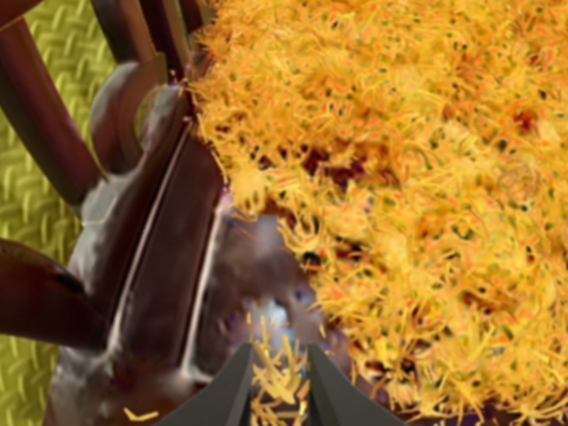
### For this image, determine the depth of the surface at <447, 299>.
15.3 centimeters.

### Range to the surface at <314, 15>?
21.4 centimeters.

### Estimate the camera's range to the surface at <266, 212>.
21.3 centimeters.

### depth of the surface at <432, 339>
14.8 centimeters.

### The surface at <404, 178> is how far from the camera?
17.1 centimeters.

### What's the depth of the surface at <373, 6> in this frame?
18.9 centimeters.

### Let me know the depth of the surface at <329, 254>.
18.6 centimeters.

